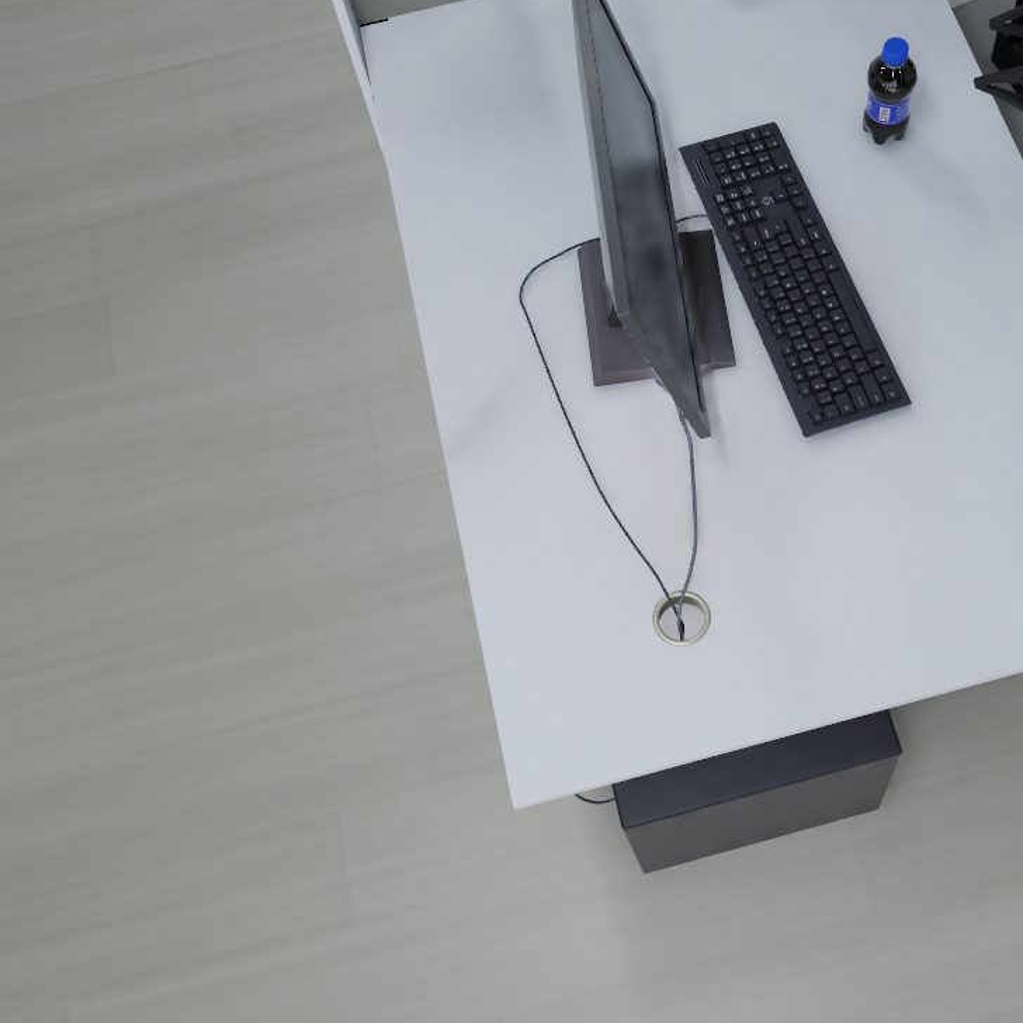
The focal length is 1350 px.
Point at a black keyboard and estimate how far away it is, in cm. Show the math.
Location: (770, 229)
Endpoints: (743, 298), (841, 255)
Apparent span = sqrt((841 - 743)^2 + (298 - 255)^2) = 107 px
True span ≈ 13.6 cm
Distance from the camera = focal length * true span / apparent span = 1350 * 13.6 / 107 = 171.6 cm
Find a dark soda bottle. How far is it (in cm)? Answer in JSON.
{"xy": [884, 90], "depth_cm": 165.2}
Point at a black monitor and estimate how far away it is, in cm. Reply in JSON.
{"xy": [678, 332], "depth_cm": 144.5}
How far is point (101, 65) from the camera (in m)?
2.876
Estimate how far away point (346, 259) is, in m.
2.622
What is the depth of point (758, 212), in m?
1.688
